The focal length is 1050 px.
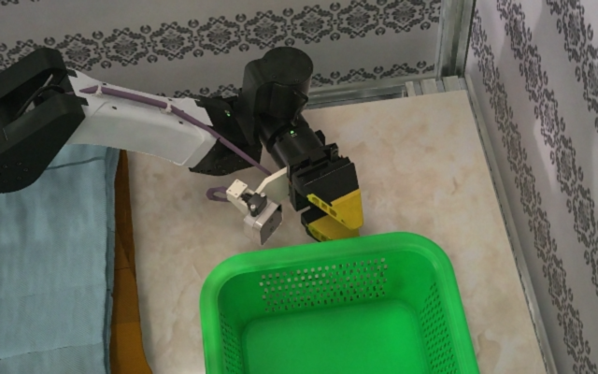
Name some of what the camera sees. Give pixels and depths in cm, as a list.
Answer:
- green basket (348, 345): 115.6 cm

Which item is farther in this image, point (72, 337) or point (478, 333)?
point (478, 333)

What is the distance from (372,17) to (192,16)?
9.05 inches

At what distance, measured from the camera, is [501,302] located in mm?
1182

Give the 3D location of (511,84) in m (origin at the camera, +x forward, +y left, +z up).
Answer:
(1.190, -0.242, 0.116)

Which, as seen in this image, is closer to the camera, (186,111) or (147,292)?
(186,111)

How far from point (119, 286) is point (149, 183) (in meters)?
0.185

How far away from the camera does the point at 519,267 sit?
1217 mm

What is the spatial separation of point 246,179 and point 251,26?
197mm

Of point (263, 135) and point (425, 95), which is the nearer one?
point (263, 135)

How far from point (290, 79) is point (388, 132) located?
237 millimetres

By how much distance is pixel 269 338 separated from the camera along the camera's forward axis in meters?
1.164

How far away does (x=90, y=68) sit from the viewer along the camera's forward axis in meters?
1.350

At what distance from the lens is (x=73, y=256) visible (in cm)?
110.8

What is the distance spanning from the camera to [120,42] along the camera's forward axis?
1.318 m

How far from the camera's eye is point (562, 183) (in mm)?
1055

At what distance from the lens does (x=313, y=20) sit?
4.363 feet

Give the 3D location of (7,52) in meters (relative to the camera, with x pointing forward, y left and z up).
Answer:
(1.306, 0.364, 0.168)
